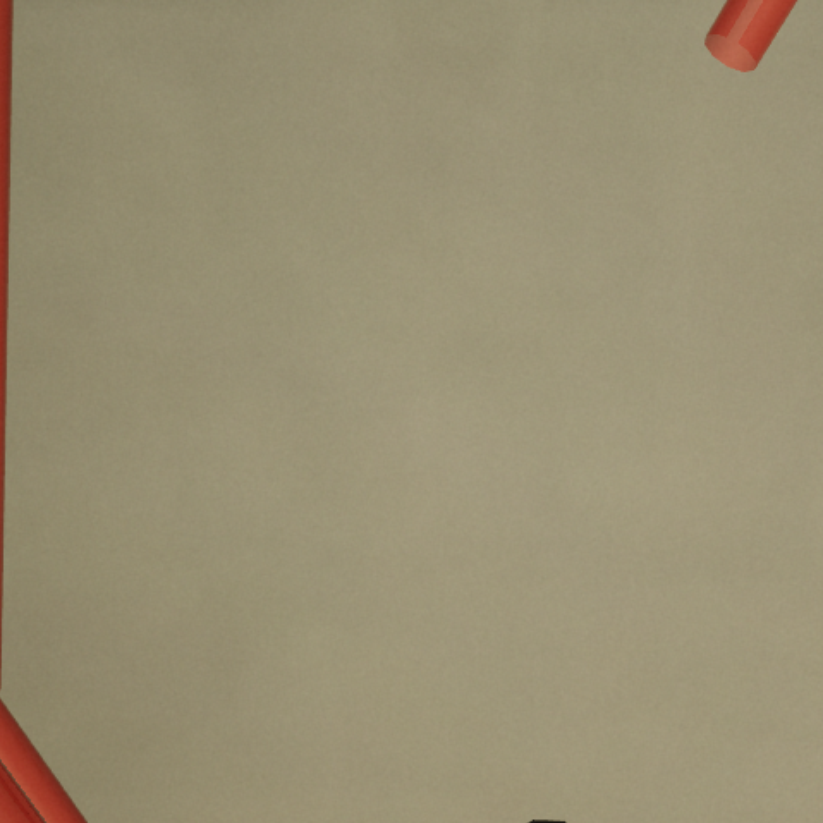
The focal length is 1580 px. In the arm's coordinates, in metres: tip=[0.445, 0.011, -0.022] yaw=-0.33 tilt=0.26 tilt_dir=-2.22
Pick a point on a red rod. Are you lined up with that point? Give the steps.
Red rod: at (734, 42)
Spot straight below the gripper: (762, 323)
Offset right in the picture: about -0.003 m
Offset up in the picture: about 0.035 m
Picture right, in the arm's axes = (cos(yaw), sin(yaw)) = (cos(-0.33), sin(-0.33)) = (0.946, -0.324)
Picture up, in the arm's axes = (-sin(yaw), cos(yaw)) = (0.324, 0.946)
Move = offset right * picture right + offset up * picture up = -0.003 * (0.946, -0.324) + 0.035 * (0.324, 0.946) = (0.009, 0.034) m
Goal = tip + move = (0.445, 0.011) + (0.009, 0.034) = (0.454, 0.045) m
Length of the move = sqrt(0.009^2 + 0.034^2) = 0.035 m
Lined up (within 0.02 m)? 0.035 >= 0.02, so no
